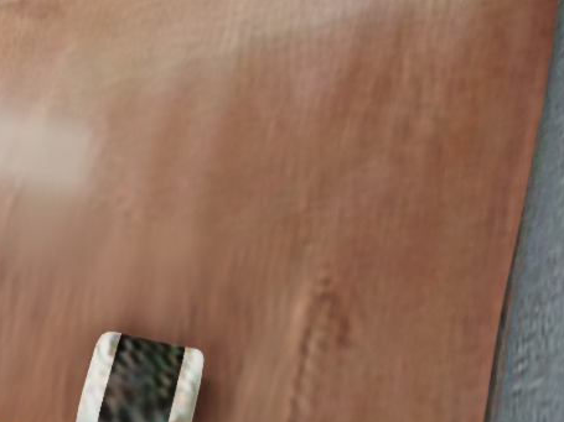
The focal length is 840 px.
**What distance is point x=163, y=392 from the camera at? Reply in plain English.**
Maybe 25.3 cm.

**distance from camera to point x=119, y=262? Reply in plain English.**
29.7 cm from the camera.

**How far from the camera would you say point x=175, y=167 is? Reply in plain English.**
Its depth is about 31.2 cm.

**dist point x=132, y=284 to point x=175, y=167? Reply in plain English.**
Best guess: 4.7 cm.

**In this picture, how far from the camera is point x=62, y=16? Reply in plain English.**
About 32.3 cm from the camera.

